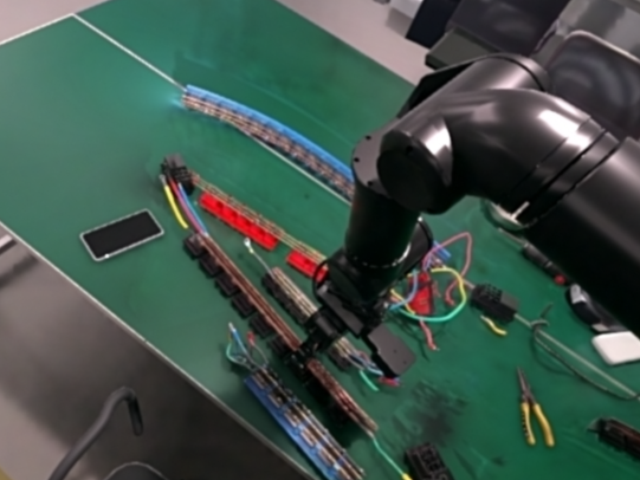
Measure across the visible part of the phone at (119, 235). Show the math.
Physical size ≈ 15.1 cm
Endpoints: (87, 249), (155, 220)
Size in the image = √((155 - 87)² + (249 - 220)²) = 74 px
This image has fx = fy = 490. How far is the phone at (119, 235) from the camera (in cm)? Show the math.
Depth = focal length · physical size / size in the image = 490 · 15.1 / 74 = 100.0 cm
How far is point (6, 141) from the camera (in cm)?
107.7
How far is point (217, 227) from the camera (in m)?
1.075
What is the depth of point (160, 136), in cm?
119.1
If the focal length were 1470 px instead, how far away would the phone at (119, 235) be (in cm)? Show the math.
Depth = focal length · physical size / size in the image = 1470 · 15.1 / 74 = 300.0 cm
